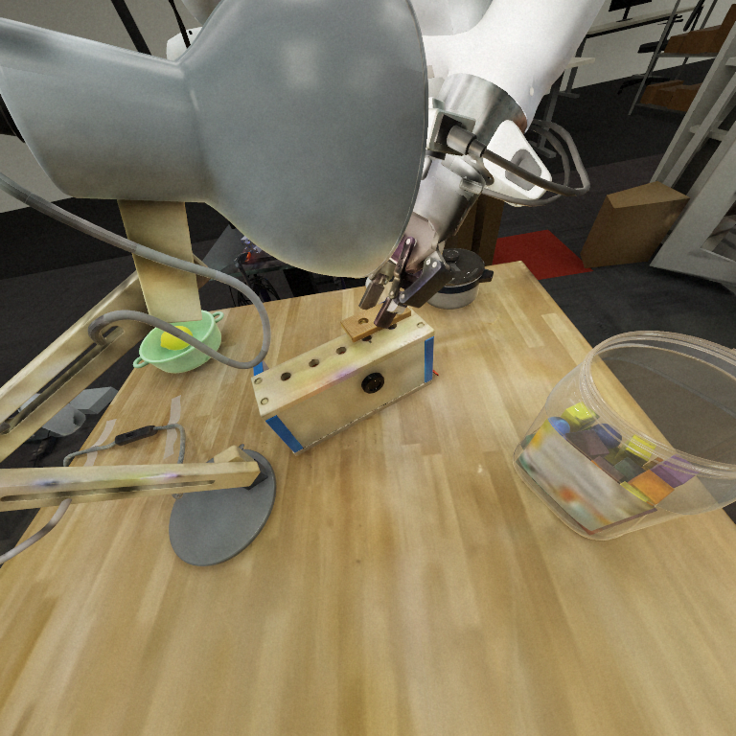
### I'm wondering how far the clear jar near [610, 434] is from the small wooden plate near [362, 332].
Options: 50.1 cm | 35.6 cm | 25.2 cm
25.2 cm

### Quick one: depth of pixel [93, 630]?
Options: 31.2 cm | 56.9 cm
31.2 cm

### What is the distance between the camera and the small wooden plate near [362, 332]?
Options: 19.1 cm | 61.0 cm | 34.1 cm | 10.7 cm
34.1 cm

